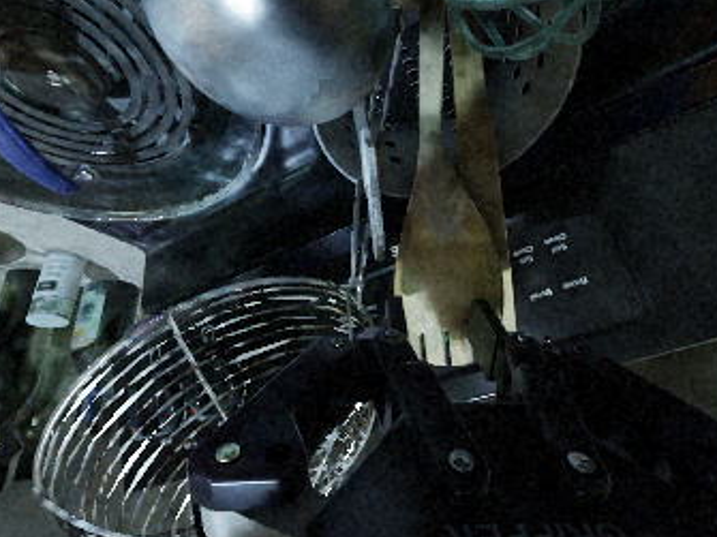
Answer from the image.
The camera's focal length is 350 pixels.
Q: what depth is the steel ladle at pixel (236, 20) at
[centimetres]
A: 8.0 cm.
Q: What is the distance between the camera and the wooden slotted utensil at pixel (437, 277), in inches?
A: 7.2 in.
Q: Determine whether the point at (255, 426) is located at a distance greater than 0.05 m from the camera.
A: Yes.
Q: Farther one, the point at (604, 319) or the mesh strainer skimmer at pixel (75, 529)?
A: The point at (604, 319).
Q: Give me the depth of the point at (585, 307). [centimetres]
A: 21.5 cm.
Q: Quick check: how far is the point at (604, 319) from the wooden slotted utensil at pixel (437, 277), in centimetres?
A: 12.5 cm.
